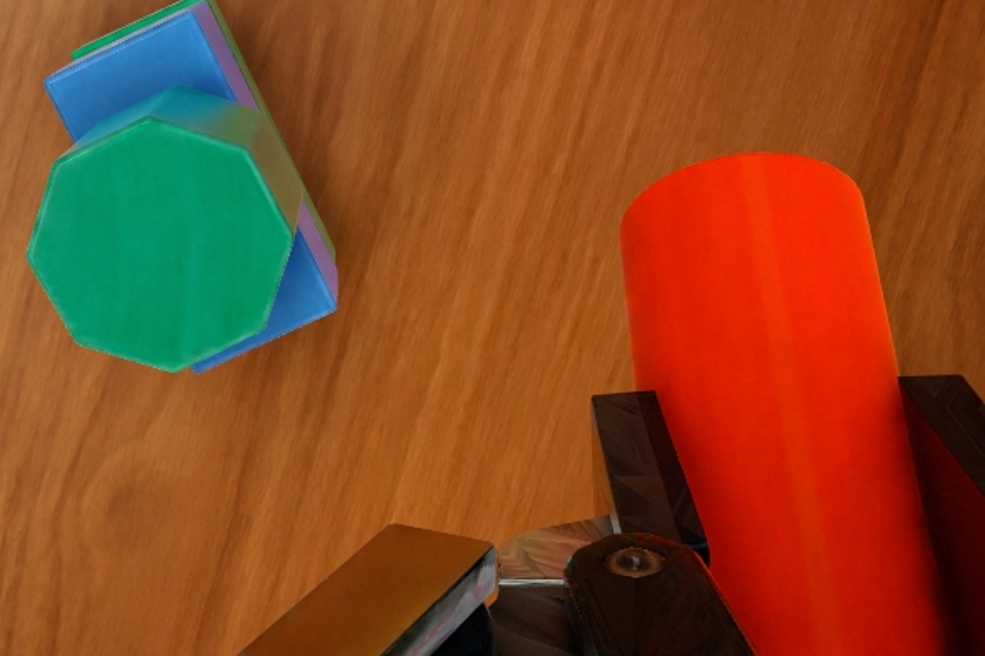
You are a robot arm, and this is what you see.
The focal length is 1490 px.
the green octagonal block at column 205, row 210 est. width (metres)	0.037
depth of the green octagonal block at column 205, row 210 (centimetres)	22.5
